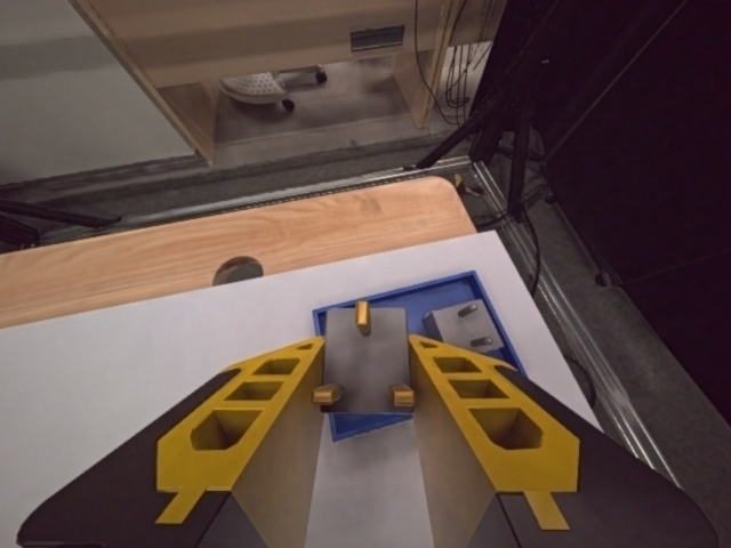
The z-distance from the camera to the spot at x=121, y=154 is nine hundred ninety-one millimetres.
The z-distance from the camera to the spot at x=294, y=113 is one thousand two hundred seventy-eight millimetres.
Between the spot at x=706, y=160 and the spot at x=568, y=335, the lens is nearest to the spot at x=706, y=160.
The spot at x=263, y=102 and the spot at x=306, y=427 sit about one thousand five hundred ninety-nine millimetres from each other.
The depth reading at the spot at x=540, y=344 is one hundred sixty-three millimetres.
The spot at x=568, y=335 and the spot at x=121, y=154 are one thousand nine hundred ninety-three millimetres apart.
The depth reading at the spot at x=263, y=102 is one thousand one hundred eighty-seven millimetres.
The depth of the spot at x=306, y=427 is sixty-two millimetres.
